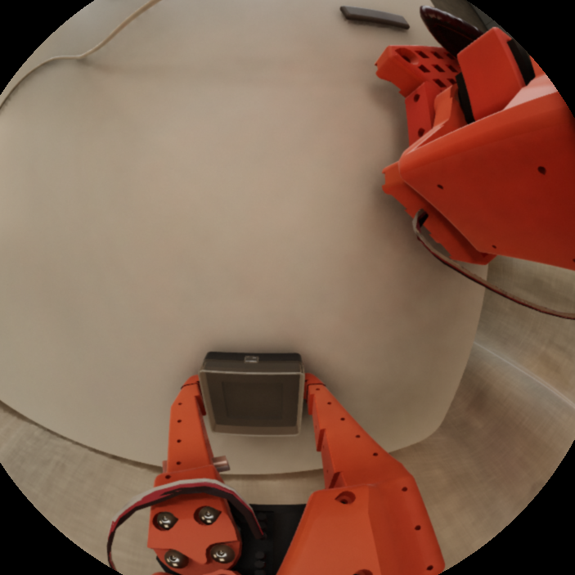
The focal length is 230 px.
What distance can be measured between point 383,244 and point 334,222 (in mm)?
25

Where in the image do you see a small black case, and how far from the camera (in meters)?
(251,385), 0.089 meters

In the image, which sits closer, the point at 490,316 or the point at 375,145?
the point at 375,145

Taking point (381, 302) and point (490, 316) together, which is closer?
point (381, 302)

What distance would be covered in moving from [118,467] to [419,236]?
27.6 cm

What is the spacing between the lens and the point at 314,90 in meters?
0.078

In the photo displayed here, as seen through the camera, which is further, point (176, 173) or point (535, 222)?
point (176, 173)

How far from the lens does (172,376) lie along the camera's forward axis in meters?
0.106

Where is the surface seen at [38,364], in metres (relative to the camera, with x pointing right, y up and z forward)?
(-0.194, -0.064, 0.098)

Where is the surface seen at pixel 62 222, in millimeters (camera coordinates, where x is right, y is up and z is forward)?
(-123, 34, 80)

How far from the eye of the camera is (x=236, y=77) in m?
0.073

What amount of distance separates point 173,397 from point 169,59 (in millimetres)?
185

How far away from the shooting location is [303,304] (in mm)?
101

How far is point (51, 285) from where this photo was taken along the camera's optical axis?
0.087m

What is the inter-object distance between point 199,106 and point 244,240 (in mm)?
67

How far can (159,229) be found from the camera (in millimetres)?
88

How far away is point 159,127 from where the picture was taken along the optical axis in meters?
0.076

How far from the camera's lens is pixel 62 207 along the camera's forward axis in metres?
0.078
